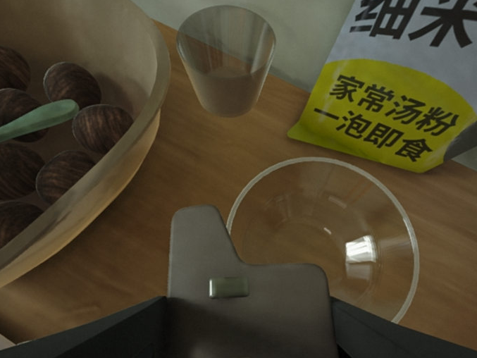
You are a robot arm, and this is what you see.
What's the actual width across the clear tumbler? 7.7 cm
